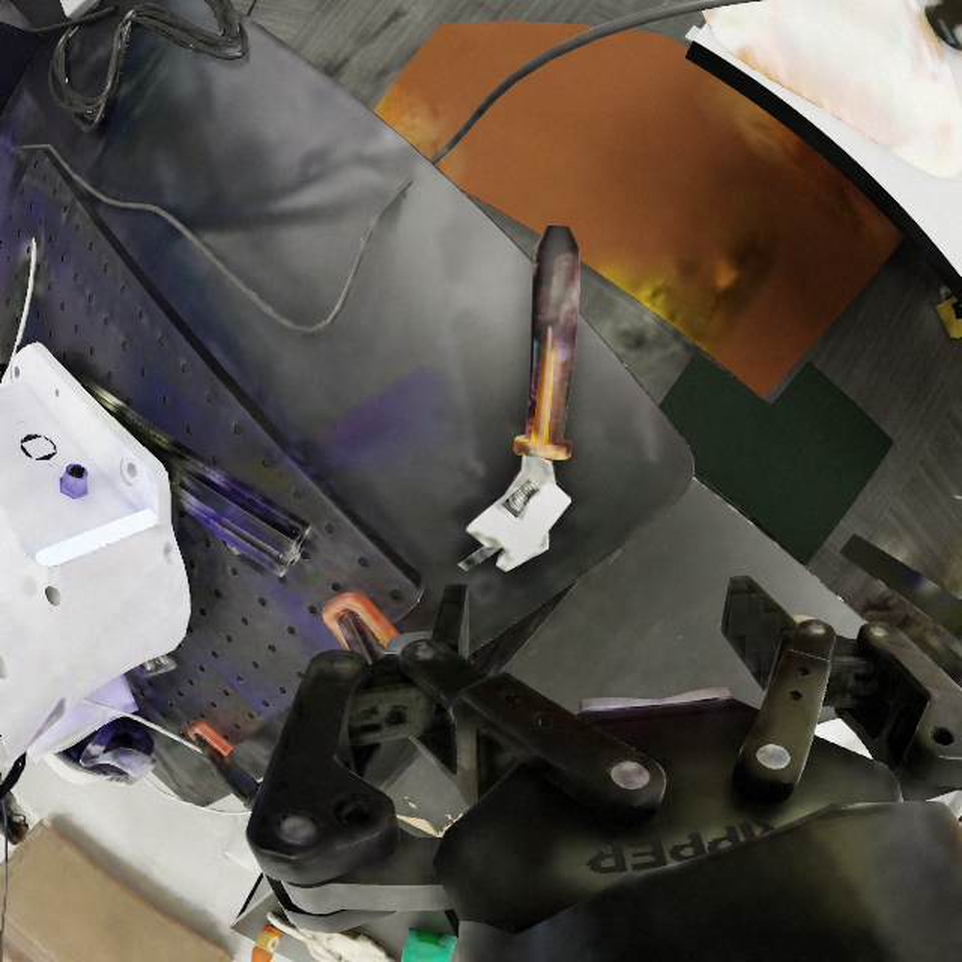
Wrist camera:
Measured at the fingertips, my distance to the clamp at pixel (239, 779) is 348 mm.
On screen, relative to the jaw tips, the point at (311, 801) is lower.
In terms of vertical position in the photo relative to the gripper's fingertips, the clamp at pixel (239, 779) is further down.
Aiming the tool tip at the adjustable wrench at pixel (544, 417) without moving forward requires 13 mm to the left and 52 mm up.
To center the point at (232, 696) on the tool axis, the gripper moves 229 mm to the left and 154 mm down.
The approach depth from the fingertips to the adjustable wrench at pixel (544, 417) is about 73 mm.
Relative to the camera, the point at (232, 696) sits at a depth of 318 mm.
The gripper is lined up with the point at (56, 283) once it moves 347 mm to the left and 156 mm up.
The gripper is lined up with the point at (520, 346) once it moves 24 mm to the left and 84 mm up.
